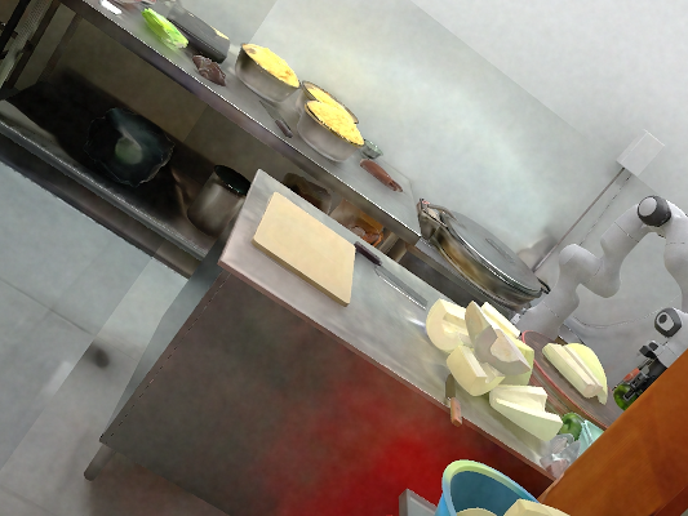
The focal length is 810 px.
Along the viewing direction, how far away is the yellow food at 323,114?
The camera is 3.35 meters from the yellow food at 323,114.
Check which of point 577,283 and the clear plastic bag at 571,449 is farther from the camera.
The farther one is point 577,283.
What's the distance from my viewpoint to the cream cutting board at 319,267?
It's 2.25 meters away.
What's the distance between the cream cutting board at 319,267 and the clear plastic bag at 571,449?
Roughly 0.85 meters.
the depth at point 644,470?
That's 1.86 meters.
Which is closer to the camera if you compare point 371,390 and point 474,270?
It looks like point 371,390 is nearer.
Camera distance of point 496,467?
Its depth is about 2.17 meters.
At what distance from the camera does point 461,355 appear?
It's about 2.18 meters away.
